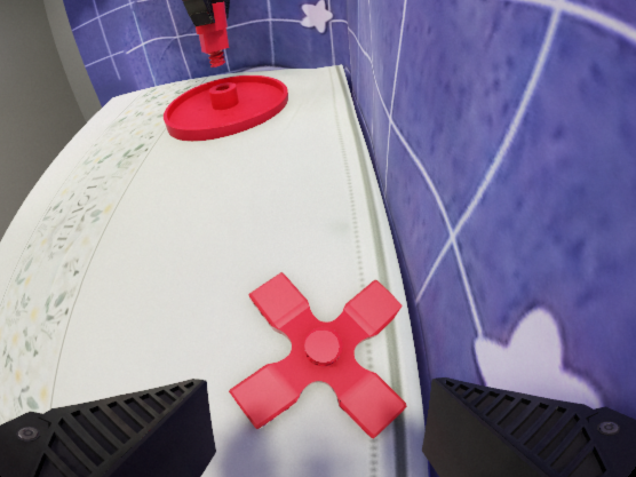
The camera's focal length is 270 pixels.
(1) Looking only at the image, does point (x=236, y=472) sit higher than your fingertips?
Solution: no
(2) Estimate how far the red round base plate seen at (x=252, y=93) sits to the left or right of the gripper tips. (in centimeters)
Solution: left 10.4 centimetres
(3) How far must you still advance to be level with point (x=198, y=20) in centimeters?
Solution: approx. 12.8 centimetres
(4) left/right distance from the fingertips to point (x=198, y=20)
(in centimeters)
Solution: left 14.3 centimetres
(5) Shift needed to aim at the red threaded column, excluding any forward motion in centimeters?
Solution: left 12.8 centimetres / up 34.1 centimetres
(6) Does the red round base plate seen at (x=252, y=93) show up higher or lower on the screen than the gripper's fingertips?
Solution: higher
